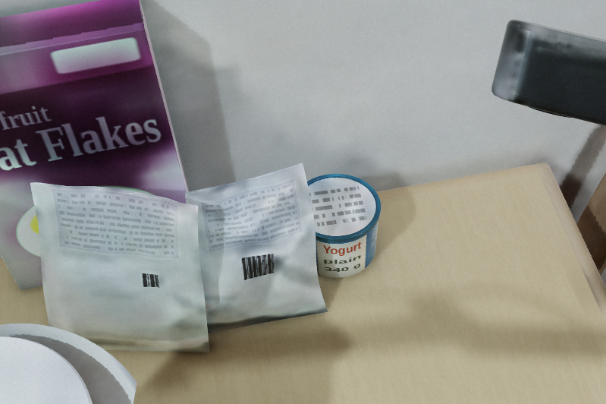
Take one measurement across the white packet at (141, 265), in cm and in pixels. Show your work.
Actual size ≈ 25.5 cm
Edge pixels: (41, 273), (316, 252)
Size in the image = √((316 - 41)² + (273 - 252)²) = 276 px
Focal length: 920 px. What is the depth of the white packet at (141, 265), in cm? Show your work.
Distance = focal length · actual size / size in the image = 920 · 25.5 / 276 = 85.0 cm
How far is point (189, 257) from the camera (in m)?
0.834
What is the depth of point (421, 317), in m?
0.953
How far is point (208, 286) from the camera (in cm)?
89.1
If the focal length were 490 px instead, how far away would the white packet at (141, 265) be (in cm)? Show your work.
Distance = focal length · actual size / size in the image = 490 · 25.5 / 276 = 45.3 cm
